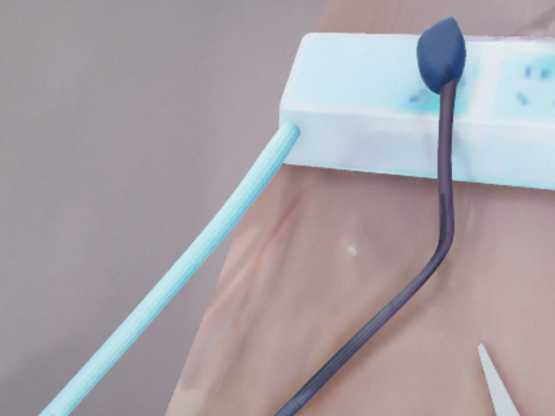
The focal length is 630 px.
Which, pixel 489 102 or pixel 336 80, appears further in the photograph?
pixel 336 80

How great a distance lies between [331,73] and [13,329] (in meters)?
1.125

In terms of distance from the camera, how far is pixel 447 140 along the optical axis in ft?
0.796

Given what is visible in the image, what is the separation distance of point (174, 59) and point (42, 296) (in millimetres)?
666

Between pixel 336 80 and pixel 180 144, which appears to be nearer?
pixel 336 80

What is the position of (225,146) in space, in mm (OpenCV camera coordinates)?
(-111, -129, 1366)

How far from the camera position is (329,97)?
27.2cm

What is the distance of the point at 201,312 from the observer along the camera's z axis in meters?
1.139

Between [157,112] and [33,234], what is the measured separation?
39.0 cm

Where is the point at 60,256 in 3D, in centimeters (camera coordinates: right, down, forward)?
(-44.7, 10.0, 130.1)

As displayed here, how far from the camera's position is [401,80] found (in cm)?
26.8

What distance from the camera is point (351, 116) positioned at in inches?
10.45

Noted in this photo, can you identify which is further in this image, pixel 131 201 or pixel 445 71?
pixel 131 201

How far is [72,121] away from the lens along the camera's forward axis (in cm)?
153.9

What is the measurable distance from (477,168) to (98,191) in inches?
47.87

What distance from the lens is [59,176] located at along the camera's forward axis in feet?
4.725

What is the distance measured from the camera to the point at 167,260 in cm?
122.7
